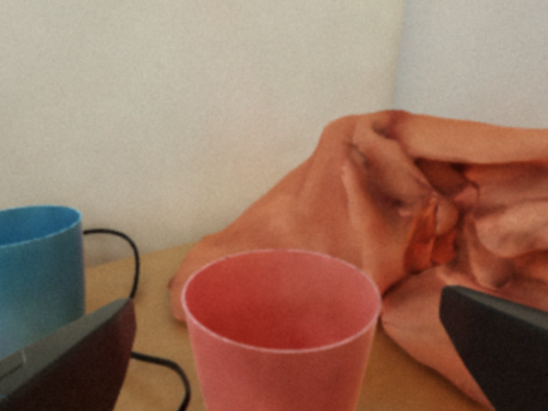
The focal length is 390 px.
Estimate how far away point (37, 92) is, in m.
0.33
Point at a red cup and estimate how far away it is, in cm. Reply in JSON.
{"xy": [271, 397], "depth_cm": 12.6}
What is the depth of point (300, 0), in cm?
43.3
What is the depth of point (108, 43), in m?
0.34
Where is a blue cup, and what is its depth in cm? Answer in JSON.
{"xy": [20, 246], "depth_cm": 20.5}
